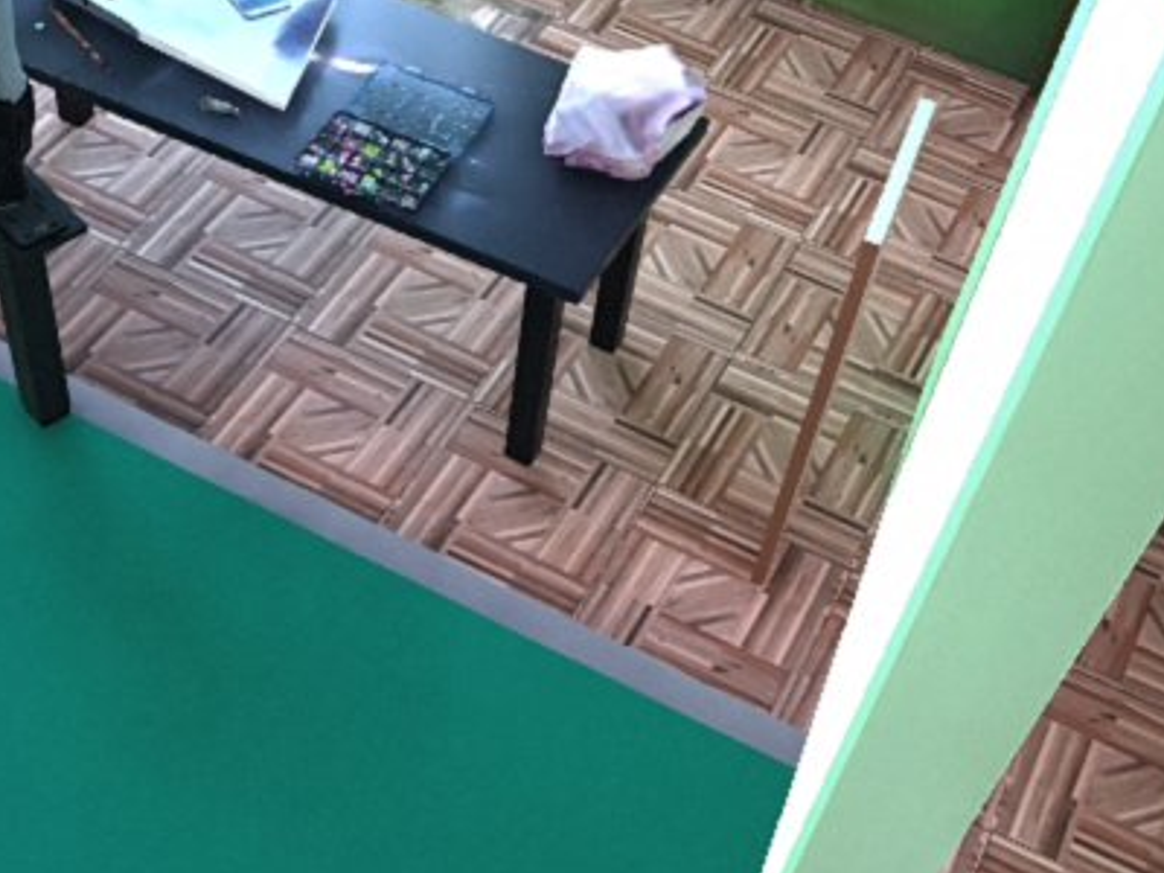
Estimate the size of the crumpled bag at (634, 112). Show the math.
Actual size ≈ 17.8 cm
Edge pixels: (564, 84), (686, 133)
Size in pixels = sqrt((686 - 564)^2 + (133 - 84)^2) = 131 px
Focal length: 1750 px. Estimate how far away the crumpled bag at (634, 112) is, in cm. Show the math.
Depth = focal length * actual size / size in pixels = 1750 * 17.8 / 131 = 237.8 cm
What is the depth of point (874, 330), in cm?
285.8
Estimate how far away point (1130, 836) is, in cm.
232.9
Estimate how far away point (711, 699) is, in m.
2.368
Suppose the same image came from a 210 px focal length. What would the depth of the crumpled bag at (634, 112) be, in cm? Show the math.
Depth = focal length * actual size / size in pixels = 210 * 17.8 / 131 = 28.5 cm
